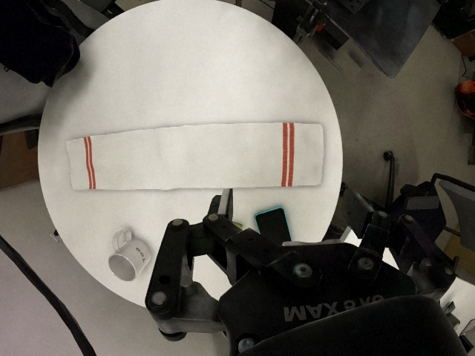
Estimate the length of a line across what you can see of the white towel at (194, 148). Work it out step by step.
Real size ≈ 14.1 cm
Edge pixels: (194, 124), (196, 188)
Size in the image = sqrt((196 - 194)^2 + (188 - 124)^2) = 64 px
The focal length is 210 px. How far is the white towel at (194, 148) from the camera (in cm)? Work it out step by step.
Distance = focal length * real size / size in the image = 210 * 14.1 / 64 = 46.3 cm
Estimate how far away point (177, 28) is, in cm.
41.1
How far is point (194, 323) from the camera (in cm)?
6.3
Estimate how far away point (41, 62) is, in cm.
25.3
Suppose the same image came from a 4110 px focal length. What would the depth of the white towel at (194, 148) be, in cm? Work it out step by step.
Distance = focal length * real size / size in the image = 4110 * 14.1 / 64 = 905.5 cm
